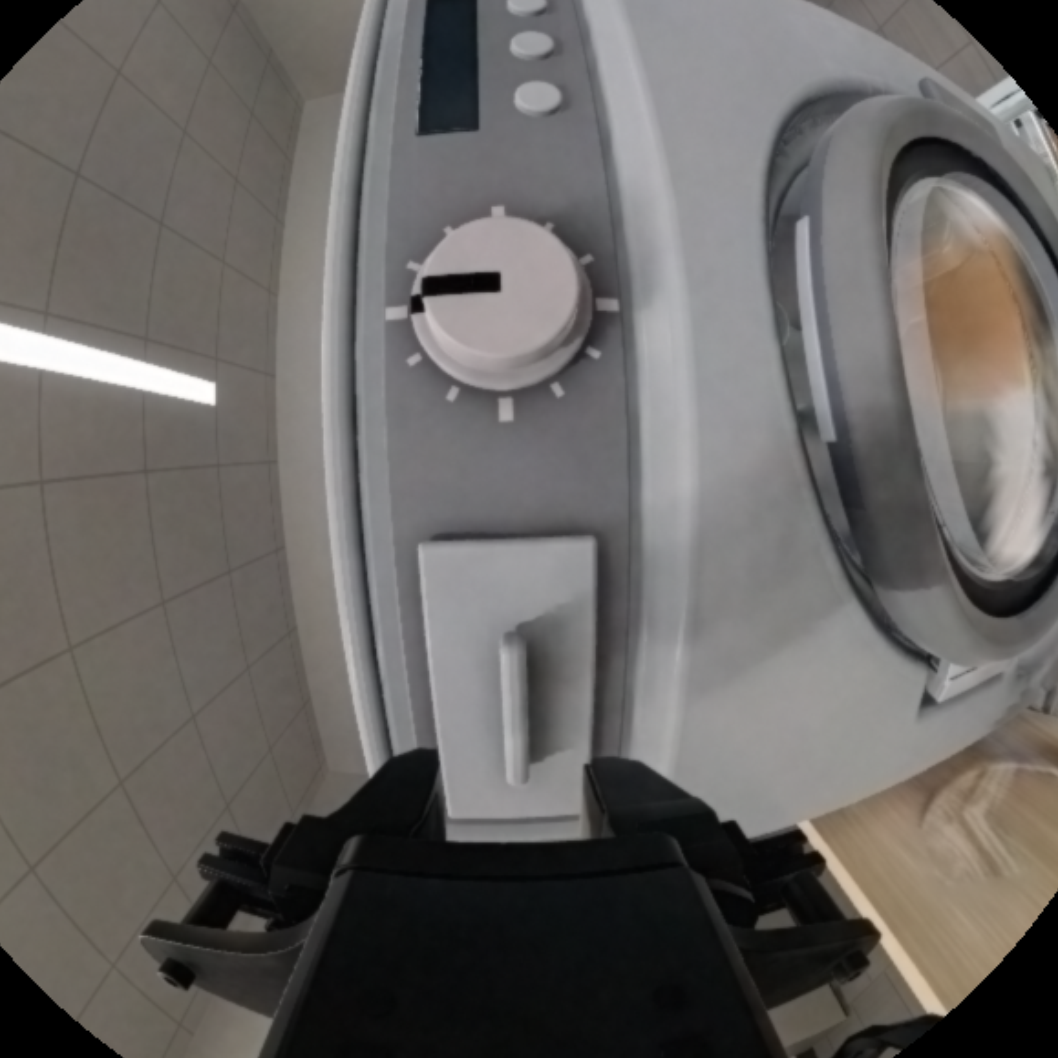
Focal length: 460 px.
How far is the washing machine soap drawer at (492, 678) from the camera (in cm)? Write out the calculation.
Real size ~ 4.9 cm
Edges: (429, 681), (595, 675)
Size in the image = sqrt((595 - 429)**2 + (681 - 675)**2) = 166 px
Depth = focal length * real size / size in the image = 460 * 4.9 / 166 = 13.6 cm
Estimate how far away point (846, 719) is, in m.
0.12
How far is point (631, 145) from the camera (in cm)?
10.7
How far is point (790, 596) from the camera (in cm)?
11.5
